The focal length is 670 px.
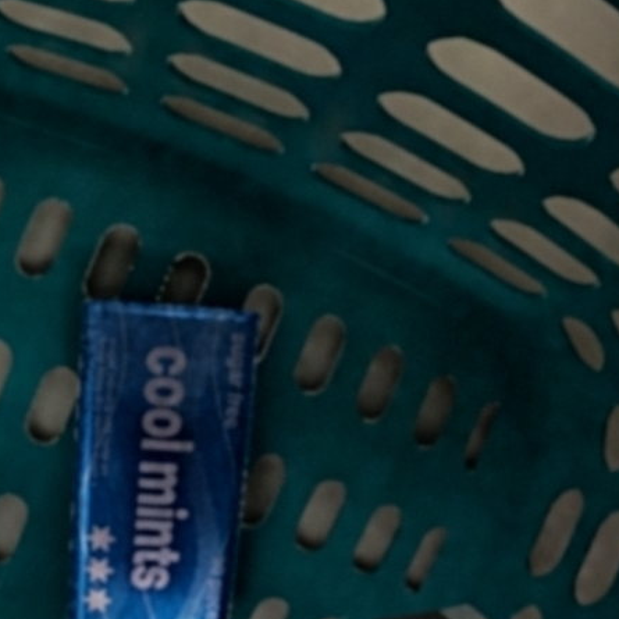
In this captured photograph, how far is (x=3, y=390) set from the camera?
0.486 ft

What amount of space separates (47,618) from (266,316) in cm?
9.7

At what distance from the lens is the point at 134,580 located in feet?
0.46

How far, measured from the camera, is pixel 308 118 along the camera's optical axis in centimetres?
11.8

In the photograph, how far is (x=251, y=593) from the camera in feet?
0.54

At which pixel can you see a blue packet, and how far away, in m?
(131, 392), 0.139 m

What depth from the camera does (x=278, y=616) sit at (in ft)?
0.56

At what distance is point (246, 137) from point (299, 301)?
0.144 feet

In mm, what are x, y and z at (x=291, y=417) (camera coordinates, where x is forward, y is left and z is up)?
(166, 4, -27)

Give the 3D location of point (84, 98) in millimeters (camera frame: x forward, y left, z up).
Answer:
(137, 48, 47)

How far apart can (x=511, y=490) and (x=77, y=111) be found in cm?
14.8

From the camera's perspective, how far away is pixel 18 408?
0.15 m

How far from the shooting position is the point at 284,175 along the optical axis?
14.8 centimetres

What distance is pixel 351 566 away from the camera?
171 millimetres

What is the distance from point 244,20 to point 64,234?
74mm

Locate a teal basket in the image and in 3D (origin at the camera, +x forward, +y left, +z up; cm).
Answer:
[536,451], at (17.6, -6.3, -3.7)

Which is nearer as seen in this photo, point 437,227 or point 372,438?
point 437,227

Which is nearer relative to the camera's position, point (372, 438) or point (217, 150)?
point (217, 150)
